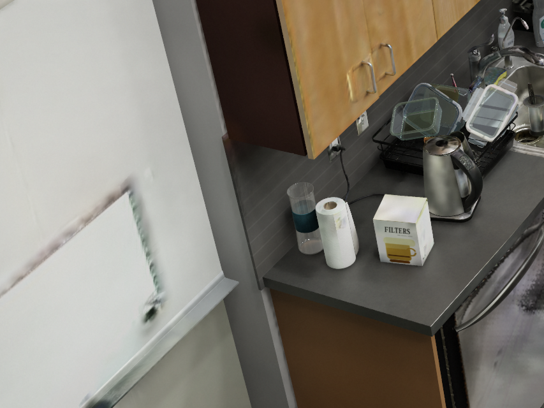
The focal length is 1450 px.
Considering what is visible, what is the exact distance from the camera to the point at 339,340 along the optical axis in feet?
14.584

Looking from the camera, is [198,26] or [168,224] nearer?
[198,26]

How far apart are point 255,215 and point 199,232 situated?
18.5 cm

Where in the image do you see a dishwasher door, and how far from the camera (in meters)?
(482, 343), 4.392 meters

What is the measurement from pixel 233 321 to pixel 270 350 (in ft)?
0.494

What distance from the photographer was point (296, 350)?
4.612m

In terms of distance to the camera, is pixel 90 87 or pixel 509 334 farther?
pixel 509 334

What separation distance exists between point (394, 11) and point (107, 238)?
1.055m

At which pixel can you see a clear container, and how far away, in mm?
(423, 113), 4837 mm

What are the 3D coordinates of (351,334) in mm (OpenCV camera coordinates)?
(242, 395, 4393)

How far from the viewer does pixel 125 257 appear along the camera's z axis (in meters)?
4.157

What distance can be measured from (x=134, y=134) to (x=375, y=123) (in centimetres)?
103.9

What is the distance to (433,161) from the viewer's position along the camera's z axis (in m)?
4.425

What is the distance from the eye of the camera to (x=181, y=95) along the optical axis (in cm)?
418.6

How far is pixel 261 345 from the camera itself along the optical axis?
15.274 ft

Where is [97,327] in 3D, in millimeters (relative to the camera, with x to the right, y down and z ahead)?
(-498, 353, 4119)

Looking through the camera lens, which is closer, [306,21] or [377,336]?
[306,21]

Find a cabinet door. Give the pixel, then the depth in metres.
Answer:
[415,27], 4.315 metres

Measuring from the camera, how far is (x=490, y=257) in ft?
14.224

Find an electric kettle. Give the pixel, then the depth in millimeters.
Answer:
(462,186), 4458 millimeters

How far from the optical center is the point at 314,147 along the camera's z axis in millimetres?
4006
